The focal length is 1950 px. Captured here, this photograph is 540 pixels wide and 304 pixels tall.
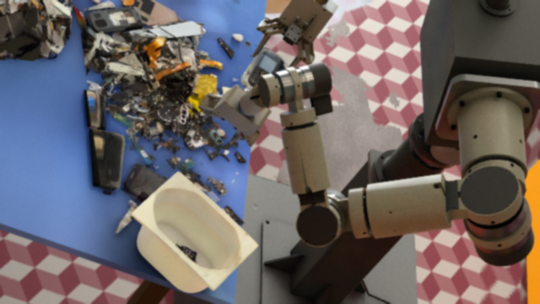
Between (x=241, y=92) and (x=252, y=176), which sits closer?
(x=241, y=92)

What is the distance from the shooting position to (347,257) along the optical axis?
165.32 inches

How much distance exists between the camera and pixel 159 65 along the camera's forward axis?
3808 mm

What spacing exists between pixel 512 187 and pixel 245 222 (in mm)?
1104

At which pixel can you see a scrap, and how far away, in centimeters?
(174, 54), 382.9 centimeters

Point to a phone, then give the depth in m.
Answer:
(106, 175), 3.641 m

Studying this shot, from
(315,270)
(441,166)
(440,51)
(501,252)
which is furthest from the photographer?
(315,270)

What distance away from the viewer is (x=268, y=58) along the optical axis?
385.2cm

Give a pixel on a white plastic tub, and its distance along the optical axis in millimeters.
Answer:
(183,205), 3615 millimeters

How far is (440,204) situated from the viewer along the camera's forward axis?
11.105 feet

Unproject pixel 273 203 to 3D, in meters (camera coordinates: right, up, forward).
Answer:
(0.009, -0.118, 4.455)

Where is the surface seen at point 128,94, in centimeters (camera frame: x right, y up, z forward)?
(-27.3, 11.1, 376.6)

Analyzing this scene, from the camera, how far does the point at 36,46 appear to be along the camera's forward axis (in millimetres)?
3729

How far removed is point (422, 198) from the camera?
339.3cm

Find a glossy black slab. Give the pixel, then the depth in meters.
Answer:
(90, 99), 3.732 meters

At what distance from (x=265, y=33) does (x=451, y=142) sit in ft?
1.38

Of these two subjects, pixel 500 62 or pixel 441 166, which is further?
pixel 441 166

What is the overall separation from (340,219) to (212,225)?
0.29m

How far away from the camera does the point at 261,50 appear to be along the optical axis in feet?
12.65

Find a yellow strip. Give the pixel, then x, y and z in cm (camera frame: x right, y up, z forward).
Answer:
[200,85], at (-13.7, 13.0, 384.3)

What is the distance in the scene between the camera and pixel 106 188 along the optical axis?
3.63 m

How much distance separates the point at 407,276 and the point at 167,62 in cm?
98.3
